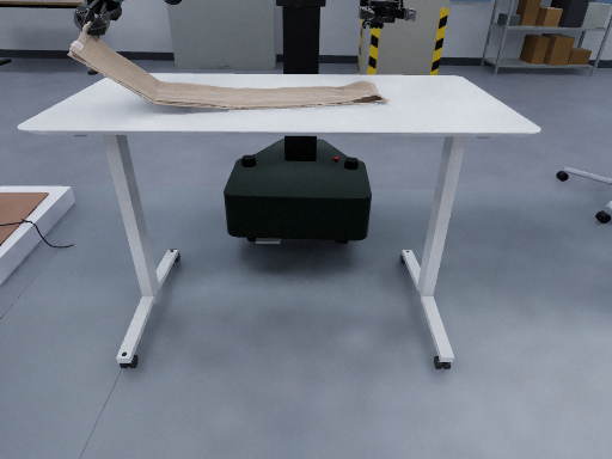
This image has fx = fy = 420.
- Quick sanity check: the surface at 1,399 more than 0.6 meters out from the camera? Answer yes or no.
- yes
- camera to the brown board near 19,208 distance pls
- about 1.99 meters
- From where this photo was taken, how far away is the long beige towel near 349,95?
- about 1.14 meters
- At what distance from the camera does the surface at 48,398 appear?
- about 1.25 meters
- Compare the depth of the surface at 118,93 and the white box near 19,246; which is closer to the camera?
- the surface at 118,93
